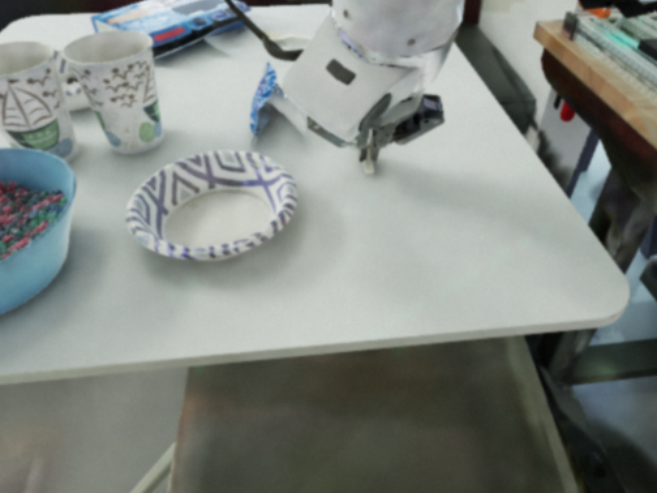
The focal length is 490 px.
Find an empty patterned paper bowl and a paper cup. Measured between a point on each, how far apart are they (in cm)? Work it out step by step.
Empty patterned paper bowl: pixel (192, 202), depth: about 49.3 cm
Paper cup: pixel (104, 73), depth: about 48.6 cm
Gap in the image plane: about 15.3 cm
Depth gap = 49.3 - 48.6 = 0.7 cm
Total distance = sqrt(gap in the image plane^2 + depth gap^2) = sqrt(15.3^2 + 0.7^2) = 15.3 cm
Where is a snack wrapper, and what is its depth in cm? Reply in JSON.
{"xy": [277, 97], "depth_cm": 62.5}
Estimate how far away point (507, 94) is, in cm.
122.0
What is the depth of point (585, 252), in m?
0.44
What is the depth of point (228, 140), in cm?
58.2
